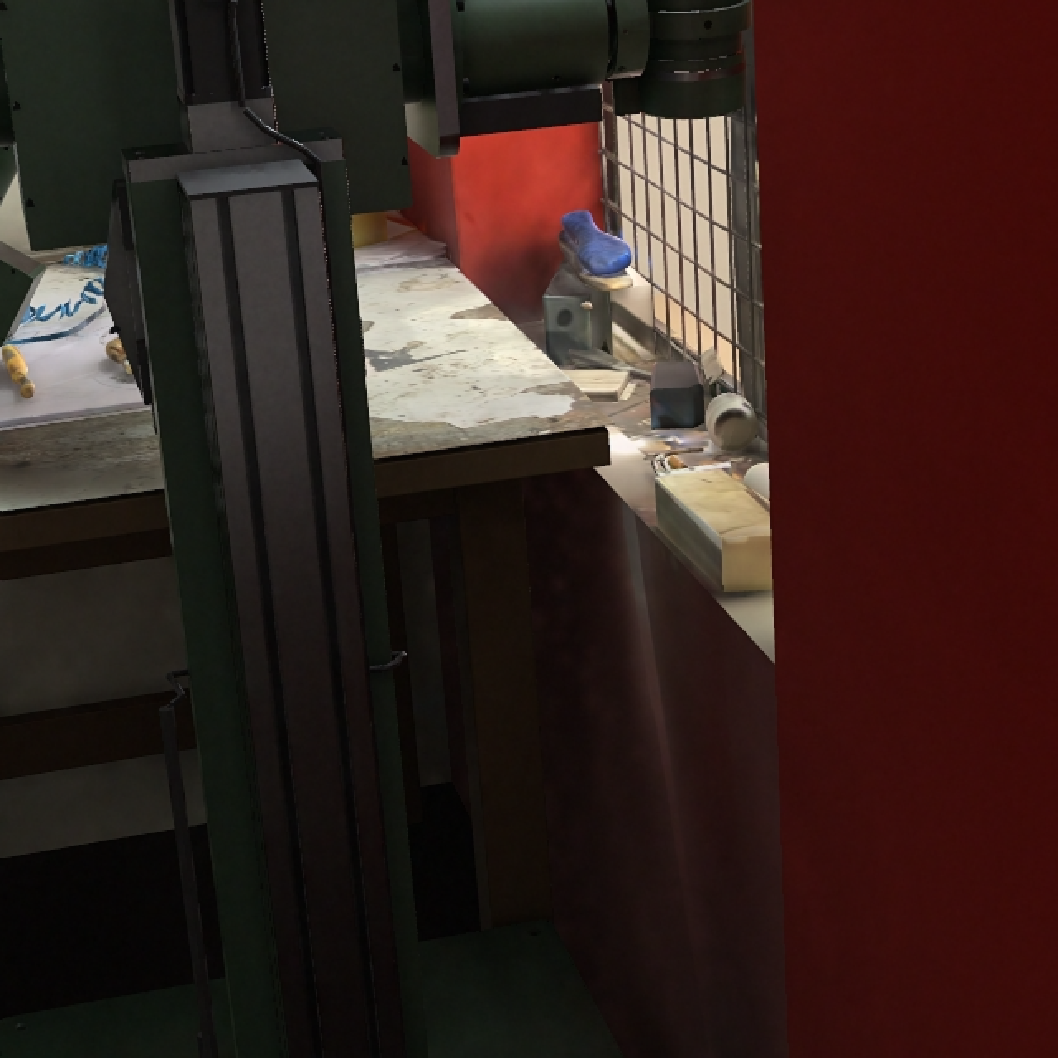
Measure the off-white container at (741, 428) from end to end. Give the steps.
True size ≈ 5.1 cm
Opposite edges: (732, 393), (732, 451)
Apparent size = 451 - 393 = 58 px
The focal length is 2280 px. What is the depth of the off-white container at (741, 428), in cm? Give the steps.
Distance from the camera = focal length × true size / apparent size = 2280 × 5.1 / 58 = 200.5 cm
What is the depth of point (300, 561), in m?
1.469
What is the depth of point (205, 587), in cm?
154.4
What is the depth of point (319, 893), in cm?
154.9
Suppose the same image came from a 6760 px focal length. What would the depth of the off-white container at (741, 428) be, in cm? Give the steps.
Distance from the camera = focal length × true size / apparent size = 6760 × 5.1 / 58 = 594.4 cm
